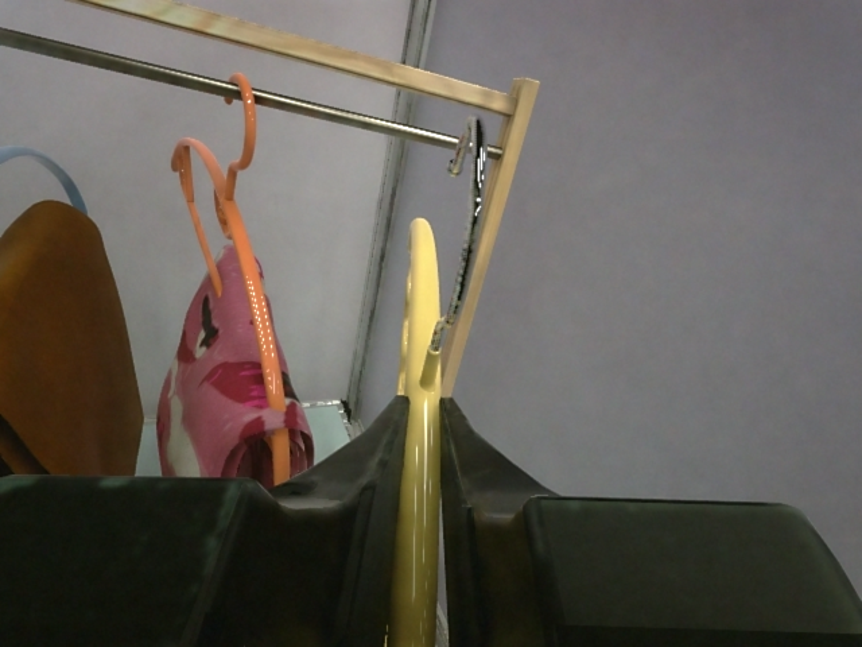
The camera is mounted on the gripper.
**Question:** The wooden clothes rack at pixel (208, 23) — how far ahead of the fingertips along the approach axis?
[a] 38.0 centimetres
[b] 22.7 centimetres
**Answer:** b

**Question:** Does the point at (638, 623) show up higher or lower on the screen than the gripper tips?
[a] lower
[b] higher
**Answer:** a

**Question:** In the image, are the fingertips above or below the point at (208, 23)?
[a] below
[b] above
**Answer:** a

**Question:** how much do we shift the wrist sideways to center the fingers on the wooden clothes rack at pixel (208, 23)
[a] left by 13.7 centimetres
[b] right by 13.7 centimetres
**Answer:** a

